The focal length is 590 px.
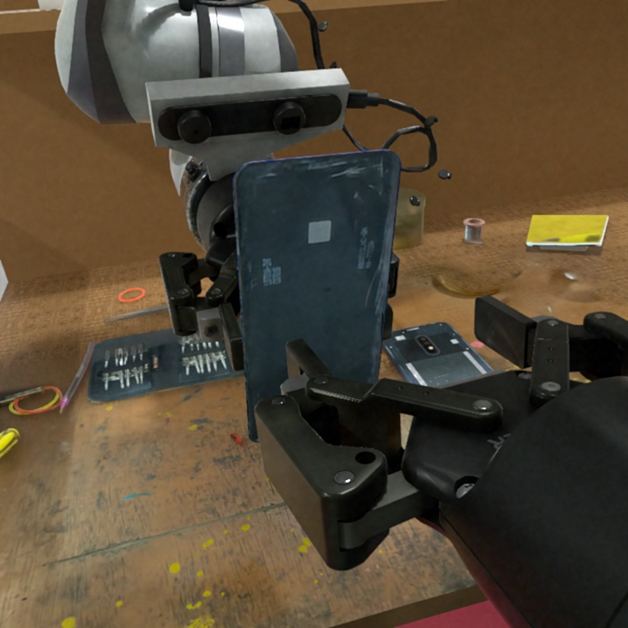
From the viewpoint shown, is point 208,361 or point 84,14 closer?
point 84,14

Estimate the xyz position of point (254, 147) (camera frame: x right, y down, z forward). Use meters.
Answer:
(-0.042, -0.117, 0.413)

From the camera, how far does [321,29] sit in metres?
0.572

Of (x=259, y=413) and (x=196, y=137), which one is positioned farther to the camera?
(x=196, y=137)

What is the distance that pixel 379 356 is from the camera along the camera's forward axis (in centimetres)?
33.3

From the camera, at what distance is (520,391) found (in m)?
0.196

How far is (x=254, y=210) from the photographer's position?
26.3 cm

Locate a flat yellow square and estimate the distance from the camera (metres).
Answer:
(543, 235), 0.788 metres

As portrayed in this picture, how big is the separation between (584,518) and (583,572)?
0.42 inches

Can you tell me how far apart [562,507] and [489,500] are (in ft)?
0.067

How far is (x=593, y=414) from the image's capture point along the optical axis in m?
0.138

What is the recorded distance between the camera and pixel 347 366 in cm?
33.5

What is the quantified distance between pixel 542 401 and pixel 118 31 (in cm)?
36.3

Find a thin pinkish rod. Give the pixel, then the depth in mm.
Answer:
(70, 392), 546 mm

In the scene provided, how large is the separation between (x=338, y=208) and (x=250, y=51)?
0.226 metres

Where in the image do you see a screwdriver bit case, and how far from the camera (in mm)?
(157, 362), 582 mm

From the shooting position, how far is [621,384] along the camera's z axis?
0.482 feet

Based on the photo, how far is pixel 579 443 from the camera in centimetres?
13.3

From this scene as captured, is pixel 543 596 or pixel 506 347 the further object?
pixel 506 347

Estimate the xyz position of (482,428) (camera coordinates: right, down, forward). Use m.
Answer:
(0.051, 0.035, 0.176)
